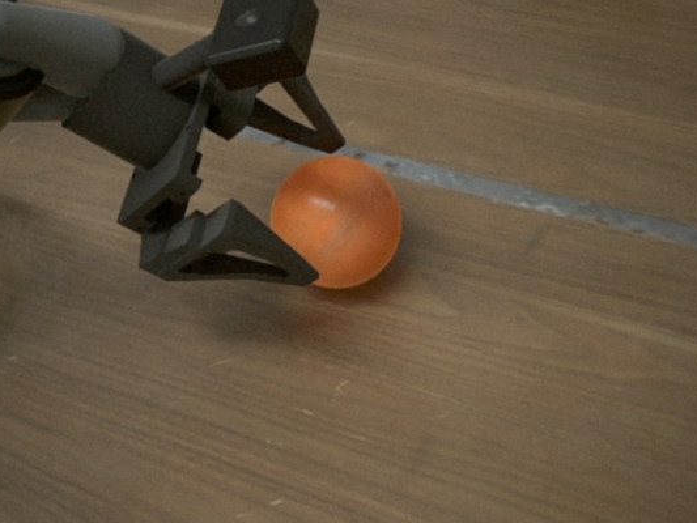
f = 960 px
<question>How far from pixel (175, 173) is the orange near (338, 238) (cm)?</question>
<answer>10.5</answer>
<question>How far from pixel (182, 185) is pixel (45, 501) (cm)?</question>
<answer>18.4</answer>
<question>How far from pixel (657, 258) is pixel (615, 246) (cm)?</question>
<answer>2.4</answer>
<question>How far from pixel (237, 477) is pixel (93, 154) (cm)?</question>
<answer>30.1</answer>
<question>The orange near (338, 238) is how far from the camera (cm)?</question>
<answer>51.2</answer>
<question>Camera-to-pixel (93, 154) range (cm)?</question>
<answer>68.7</answer>
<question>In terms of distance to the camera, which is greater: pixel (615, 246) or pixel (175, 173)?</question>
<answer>pixel (615, 246)</answer>
